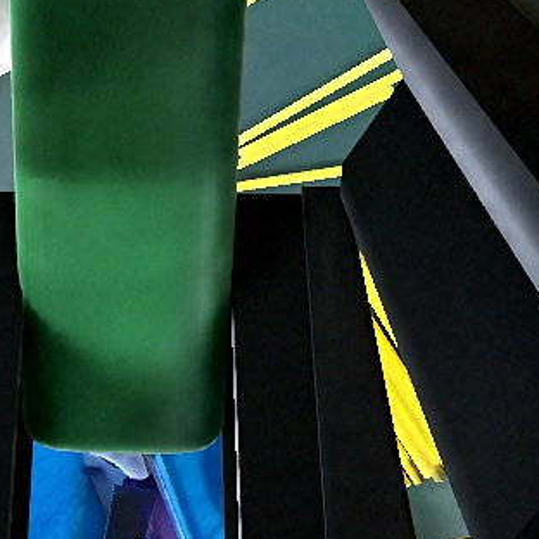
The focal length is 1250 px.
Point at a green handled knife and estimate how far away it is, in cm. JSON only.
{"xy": [139, 358], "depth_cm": 12.6}
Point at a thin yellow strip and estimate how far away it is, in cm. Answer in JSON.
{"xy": [349, 99], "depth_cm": 51.1}
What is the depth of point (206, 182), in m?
0.118
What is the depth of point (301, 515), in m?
0.113
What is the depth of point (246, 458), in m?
0.116
